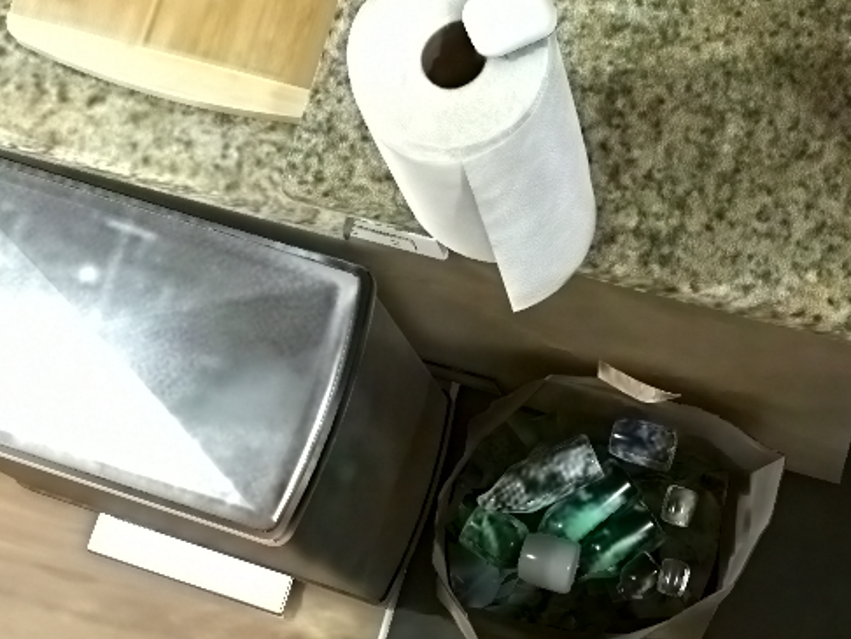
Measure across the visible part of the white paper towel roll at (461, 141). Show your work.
True size ≈ 13.5 cm
Opposite edges: (394, 175), (570, 87)
Apparent size = √((570 - 394)² + (175 - 87)²) = 197 px
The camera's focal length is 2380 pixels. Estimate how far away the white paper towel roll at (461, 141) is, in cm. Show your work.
Depth = focal length × true size / apparent size = 2380 × 13.5 / 197 = 163.1 cm
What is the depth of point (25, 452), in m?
2.129
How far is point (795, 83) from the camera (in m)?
1.836
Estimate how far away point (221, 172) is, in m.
1.978
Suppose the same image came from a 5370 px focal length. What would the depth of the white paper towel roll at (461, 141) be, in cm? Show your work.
Depth = focal length × true size / apparent size = 5370 × 13.5 / 197 = 368.0 cm
